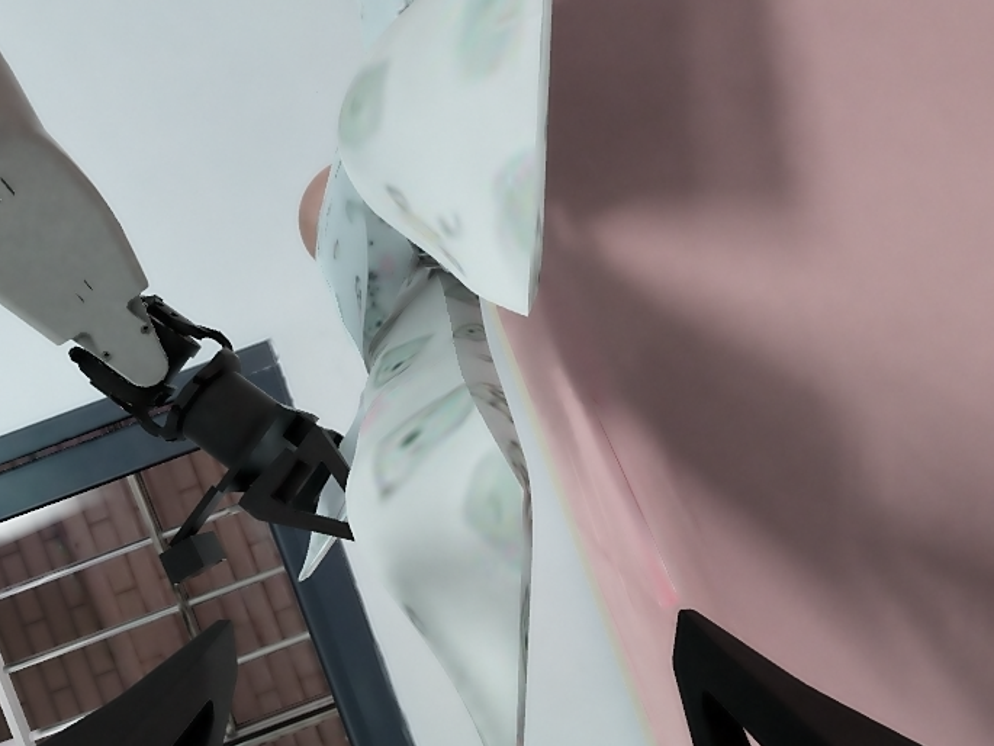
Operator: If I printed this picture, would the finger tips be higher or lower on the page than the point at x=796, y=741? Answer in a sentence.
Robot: In the picture, the finger tips appear higher than the point at x=796, y=741.
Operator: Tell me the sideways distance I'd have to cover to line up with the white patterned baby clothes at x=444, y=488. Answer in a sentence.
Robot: My estimate is 0.2cm to the left.
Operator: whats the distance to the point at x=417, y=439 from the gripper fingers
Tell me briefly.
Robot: 4.3cm.
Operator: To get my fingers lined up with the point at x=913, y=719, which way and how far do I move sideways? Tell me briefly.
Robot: 11.3cm to the right, approximately.
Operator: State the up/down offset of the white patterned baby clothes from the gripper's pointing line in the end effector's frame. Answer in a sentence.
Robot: Jog 2.7cm up.
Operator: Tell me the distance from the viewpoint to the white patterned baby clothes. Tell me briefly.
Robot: 14.3cm from the camera.
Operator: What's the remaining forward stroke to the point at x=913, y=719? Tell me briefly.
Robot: 1.7cm or so.
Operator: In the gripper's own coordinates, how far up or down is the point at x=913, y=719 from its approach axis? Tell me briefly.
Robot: Should be 4.0cm down.
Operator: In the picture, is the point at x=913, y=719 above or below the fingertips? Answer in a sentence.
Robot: The point at x=913, y=719 appears below the fingertips in the picture.
